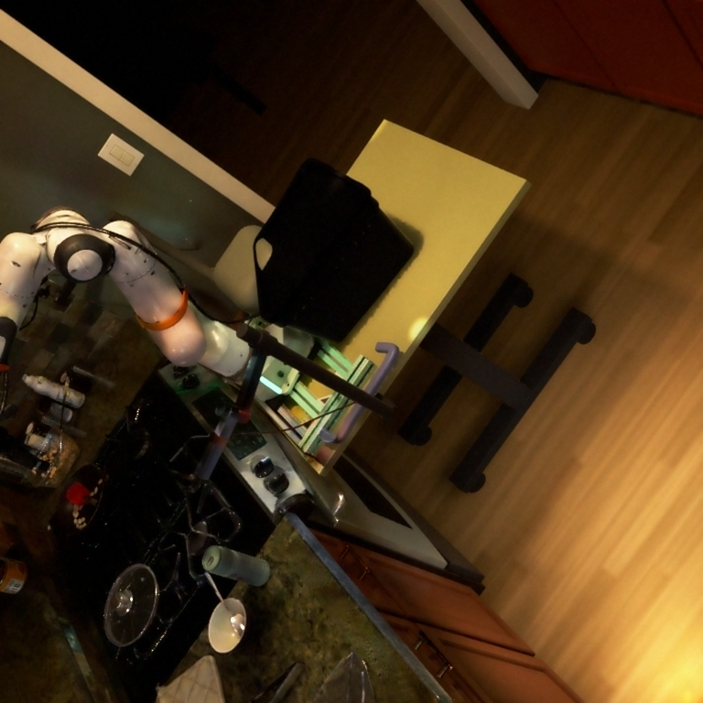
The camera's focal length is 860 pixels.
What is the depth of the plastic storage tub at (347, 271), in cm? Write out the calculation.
True span: about 34.3 cm
Edges: (308, 334), (394, 223)
Span in the image = sqrt((394 - 308)^2 + (334 - 223)^2) = 140 px
Distance from the camera = focal length * true span / span in the image = 860 * 34.3 / 140 = 210.7 cm
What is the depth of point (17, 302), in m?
1.740
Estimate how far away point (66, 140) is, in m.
2.415
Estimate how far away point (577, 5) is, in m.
2.461
